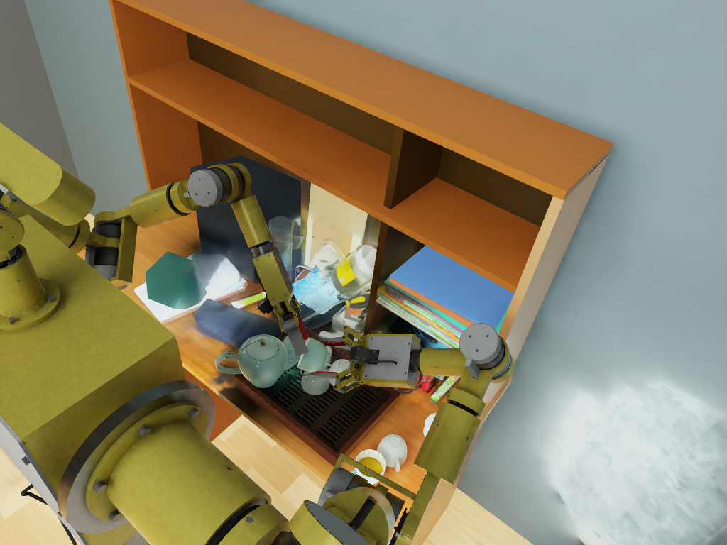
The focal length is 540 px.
Looking through the camera, the light blue rectangle seen at (324, 299) is about 142 centimetres away.
Taking depth into account, the blue teapot seen at (275, 365) and point (59, 284) are 61 centimetres apart.
In this image, the depth of the teacup seen at (319, 350) is roughly 104 centimetres.
Point (59, 284) lies at roughly 60 centimetres from the camera.
From the teacup seen at (319, 350) to the light blue rectangle seen at (324, 299) it is 39 centimetres.
